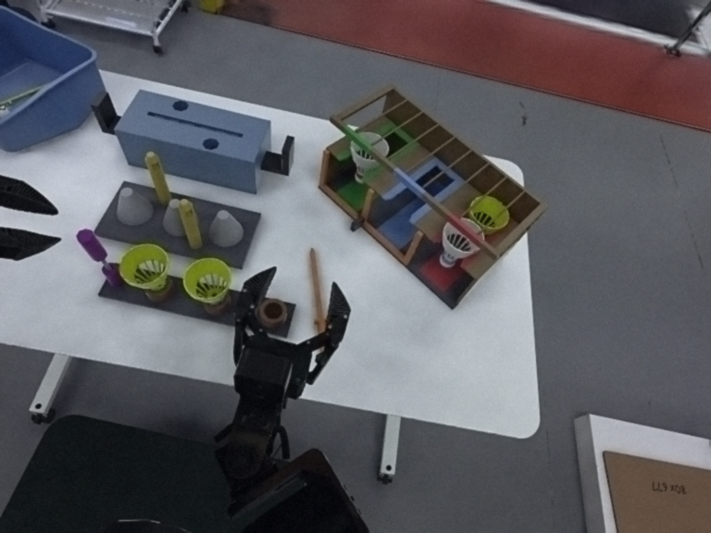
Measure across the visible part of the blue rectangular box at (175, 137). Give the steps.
Actual span ≈ 35.6 cm
Edge pixels: (96, 118), (292, 165)
Span in pixels = √((292 − 96)² + (165 − 118)²) = 202 px
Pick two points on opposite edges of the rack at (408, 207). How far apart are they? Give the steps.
Actual span ≈ 23.0 cm
Edge pixels: (376, 241), (458, 136)
Span in pixels = √((458 − 376)² + (241 − 136)²) = 133 px
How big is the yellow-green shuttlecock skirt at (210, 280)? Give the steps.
Actual span ≈ 6.8 cm
Edge pixels: (187, 269), (227, 289)
Span in pixels = √((227 − 187)² + (289 − 269)²) = 45 px
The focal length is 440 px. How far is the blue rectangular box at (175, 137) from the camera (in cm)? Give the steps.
Depth = focal length × actual span ÷ span in pixels = 440 × 35.6 ÷ 202 = 77.5 cm
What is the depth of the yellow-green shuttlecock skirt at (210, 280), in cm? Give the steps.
Depth = focal length × actual span ÷ span in pixels = 440 × 6.8 ÷ 45 = 66.5 cm
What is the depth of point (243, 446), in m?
0.435
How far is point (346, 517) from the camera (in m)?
0.425
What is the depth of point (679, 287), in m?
1.915
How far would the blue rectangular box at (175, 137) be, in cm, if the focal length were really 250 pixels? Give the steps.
Depth = focal length × actual span ÷ span in pixels = 250 × 35.6 ÷ 202 = 44.1 cm
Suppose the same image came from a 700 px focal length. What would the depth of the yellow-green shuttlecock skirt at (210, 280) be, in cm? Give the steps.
Depth = focal length × actual span ÷ span in pixels = 700 × 6.8 ÷ 45 = 105.8 cm
